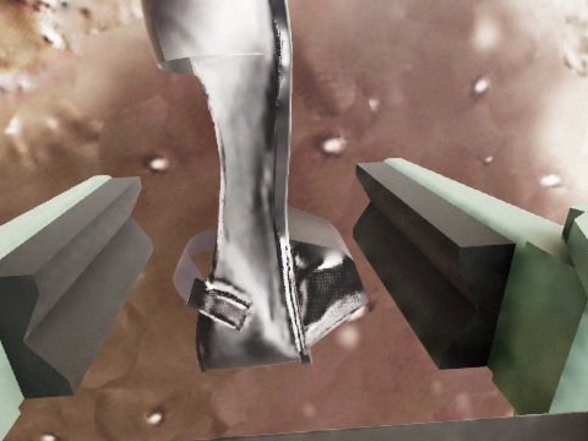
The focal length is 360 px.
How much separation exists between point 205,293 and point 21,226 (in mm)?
85

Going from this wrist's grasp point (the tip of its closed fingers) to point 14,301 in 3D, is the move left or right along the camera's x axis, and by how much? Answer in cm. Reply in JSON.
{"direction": "left", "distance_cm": 2.5}

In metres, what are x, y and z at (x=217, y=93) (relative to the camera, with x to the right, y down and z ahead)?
(-0.026, -0.042, 0.115)

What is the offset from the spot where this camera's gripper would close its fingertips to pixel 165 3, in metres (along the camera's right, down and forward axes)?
(-0.030, -0.066, 0.013)

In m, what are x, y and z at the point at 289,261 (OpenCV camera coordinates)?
(-0.002, 0.016, 0.138)

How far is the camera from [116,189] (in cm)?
7.8

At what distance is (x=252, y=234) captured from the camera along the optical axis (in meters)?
0.133

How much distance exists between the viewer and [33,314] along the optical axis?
0.151ft

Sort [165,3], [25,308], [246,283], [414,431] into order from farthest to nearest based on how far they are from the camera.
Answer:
[246,283]
[165,3]
[25,308]
[414,431]

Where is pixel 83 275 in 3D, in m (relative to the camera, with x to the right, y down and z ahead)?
(-0.040, 0.010, 0.065)

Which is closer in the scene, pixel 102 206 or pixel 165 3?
pixel 102 206

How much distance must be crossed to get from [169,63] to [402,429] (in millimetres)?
167

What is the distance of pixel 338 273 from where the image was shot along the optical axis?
0.150 metres

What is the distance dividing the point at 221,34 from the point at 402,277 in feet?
0.295

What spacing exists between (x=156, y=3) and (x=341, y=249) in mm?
112

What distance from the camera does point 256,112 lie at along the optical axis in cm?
11.5

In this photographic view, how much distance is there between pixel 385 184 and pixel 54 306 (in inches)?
2.58

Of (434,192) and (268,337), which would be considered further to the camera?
(268,337)

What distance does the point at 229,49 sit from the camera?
11.0 centimetres

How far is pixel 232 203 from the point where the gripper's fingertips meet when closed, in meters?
0.030

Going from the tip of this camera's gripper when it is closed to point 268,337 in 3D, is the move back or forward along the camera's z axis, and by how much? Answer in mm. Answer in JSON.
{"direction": "forward", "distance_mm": 49}

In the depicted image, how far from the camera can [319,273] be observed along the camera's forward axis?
0.147 metres

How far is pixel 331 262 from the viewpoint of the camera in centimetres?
14.7

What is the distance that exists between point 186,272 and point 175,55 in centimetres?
8.4

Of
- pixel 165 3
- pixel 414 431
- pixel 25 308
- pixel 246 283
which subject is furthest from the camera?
pixel 246 283

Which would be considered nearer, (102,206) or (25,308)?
(25,308)

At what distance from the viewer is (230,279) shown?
13.7 cm
